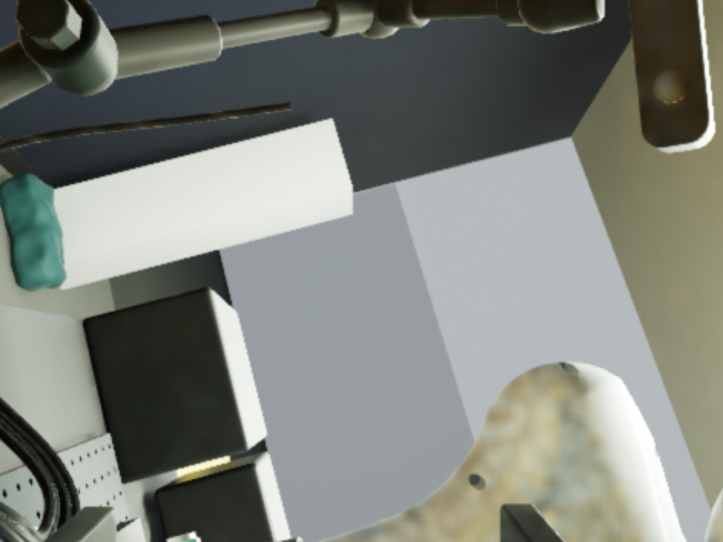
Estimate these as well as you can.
distance camera to the dark rectangular box at x=149, y=352 (centimeters)	86.7
the point at x=49, y=384 camera range (centimeters)	71.8
range to the point at x=373, y=22 (centimeters)	49.8
the point at x=13, y=398 z distance from camera (centimeters)	62.4
which nearer the point at x=43, y=60 or the point at x=114, y=459	point at x=43, y=60
camera range to the point at x=533, y=376 (centimeters)	52.4
